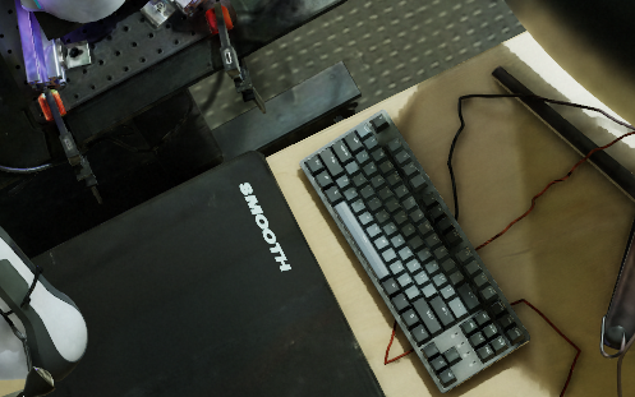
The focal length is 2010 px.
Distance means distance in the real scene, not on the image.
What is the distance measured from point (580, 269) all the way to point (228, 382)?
1.547 ft

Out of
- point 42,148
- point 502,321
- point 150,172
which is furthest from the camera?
point 150,172

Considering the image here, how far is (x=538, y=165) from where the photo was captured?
102.39 inches

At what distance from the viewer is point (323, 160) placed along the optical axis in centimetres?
259.8

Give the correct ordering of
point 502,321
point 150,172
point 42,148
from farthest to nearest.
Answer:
point 150,172
point 42,148
point 502,321

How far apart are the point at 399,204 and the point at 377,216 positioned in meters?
0.03

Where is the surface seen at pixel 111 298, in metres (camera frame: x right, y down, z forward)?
(-0.266, 0.129, 2.609)

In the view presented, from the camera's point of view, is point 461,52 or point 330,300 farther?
point 461,52

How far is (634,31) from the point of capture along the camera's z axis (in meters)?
2.10

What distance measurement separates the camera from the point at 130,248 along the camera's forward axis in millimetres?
2623

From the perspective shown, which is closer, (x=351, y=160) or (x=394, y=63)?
(x=351, y=160)

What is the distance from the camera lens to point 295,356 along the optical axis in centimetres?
256.8

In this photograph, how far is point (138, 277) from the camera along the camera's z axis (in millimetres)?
2612

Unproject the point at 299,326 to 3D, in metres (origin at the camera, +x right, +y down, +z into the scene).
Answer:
(-0.023, 0.163, 2.577)

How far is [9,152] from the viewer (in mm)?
2704

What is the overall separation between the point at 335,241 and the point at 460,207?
0.17 m

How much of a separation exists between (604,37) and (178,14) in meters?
0.77

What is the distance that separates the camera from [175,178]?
335.2cm

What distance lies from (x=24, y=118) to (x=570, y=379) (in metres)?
0.81

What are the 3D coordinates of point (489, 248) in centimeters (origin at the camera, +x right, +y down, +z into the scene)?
(22.1, 6.4, 258.1)

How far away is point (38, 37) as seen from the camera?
269.2 cm

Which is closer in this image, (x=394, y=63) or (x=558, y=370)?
(x=558, y=370)

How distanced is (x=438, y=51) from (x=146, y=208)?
3.155 ft
